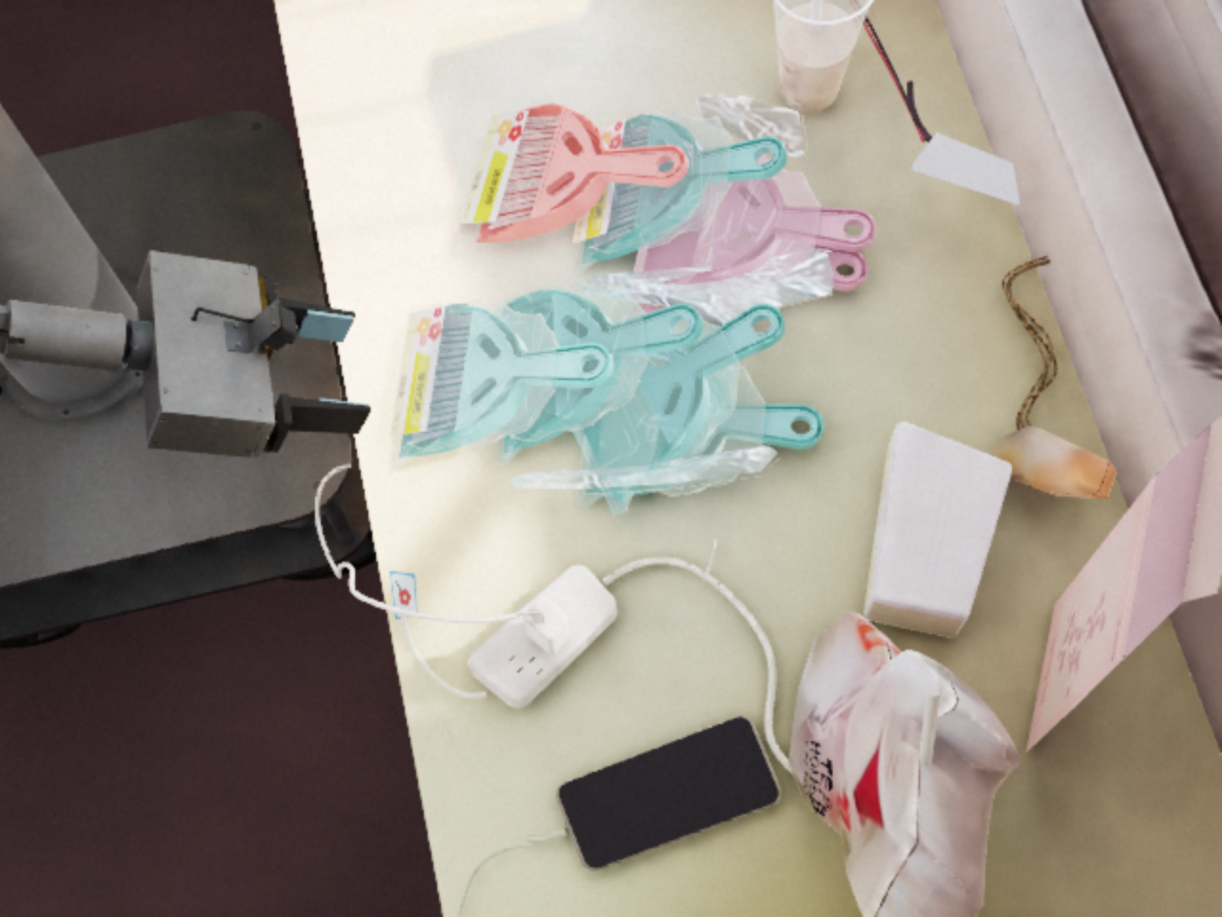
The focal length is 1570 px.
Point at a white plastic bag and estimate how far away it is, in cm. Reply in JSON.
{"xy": [909, 755], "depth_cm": 107.2}
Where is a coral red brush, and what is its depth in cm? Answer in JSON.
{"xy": [562, 172], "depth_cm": 138.5}
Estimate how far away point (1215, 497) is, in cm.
93.4
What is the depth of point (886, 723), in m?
1.097
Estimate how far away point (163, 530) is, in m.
1.697
